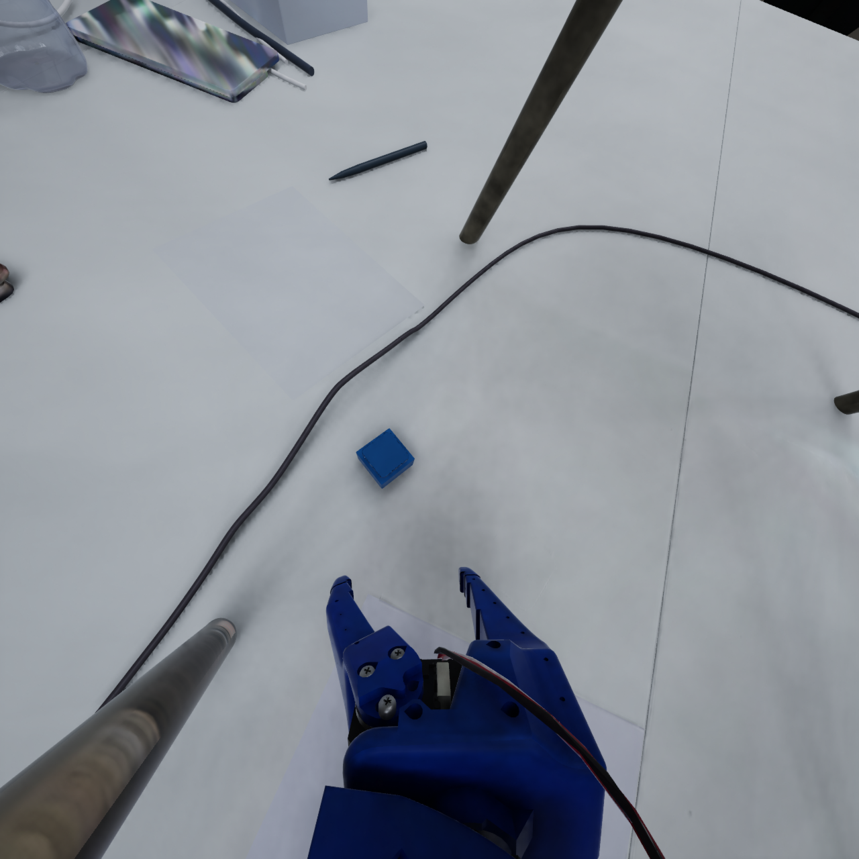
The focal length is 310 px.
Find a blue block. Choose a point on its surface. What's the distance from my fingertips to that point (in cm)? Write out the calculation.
Where the fingertips would meet: at (435, 572), depth: about 17.5 cm
Blue block: at (390, 464), depth: about 22.7 cm
Forward = object depth - fingertip depth = 22.7 - 17.5 = 5.2 cm
Right of the fingertips: about -3.2 cm
Down from the fingertips: about -5.4 cm
Distance = sqrt(forward^2 + right^2 + down^2) = sqrt(5.2^2 + (-3.2)^2 + (-5.4)^2) = 8.2 cm
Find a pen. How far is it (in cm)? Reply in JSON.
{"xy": [380, 159], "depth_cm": 36.4}
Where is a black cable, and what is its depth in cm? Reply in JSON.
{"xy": [345, 378], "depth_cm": 23.5}
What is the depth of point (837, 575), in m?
0.268
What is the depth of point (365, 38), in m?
0.463
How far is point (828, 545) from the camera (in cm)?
27.7
